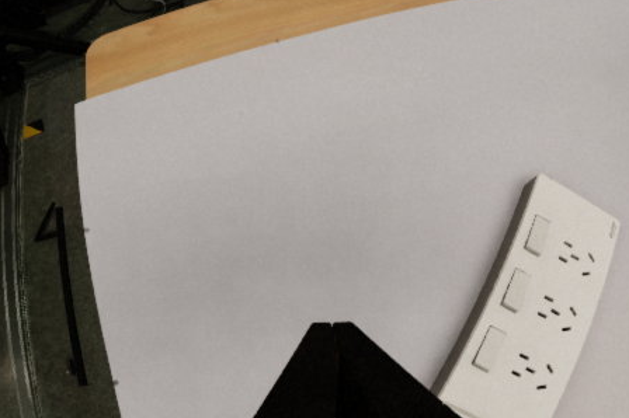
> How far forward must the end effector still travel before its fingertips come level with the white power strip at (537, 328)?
about 13.4 centimeters
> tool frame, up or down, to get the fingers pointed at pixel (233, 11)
up
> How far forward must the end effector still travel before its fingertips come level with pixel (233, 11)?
about 37.8 centimeters
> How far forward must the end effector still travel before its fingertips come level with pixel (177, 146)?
about 26.1 centimeters
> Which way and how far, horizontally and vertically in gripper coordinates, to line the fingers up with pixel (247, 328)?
3.7 centimeters left / 12.0 centimeters down
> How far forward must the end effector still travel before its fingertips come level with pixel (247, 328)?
about 17.2 centimeters
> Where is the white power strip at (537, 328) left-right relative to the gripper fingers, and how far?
16.0 centimeters right
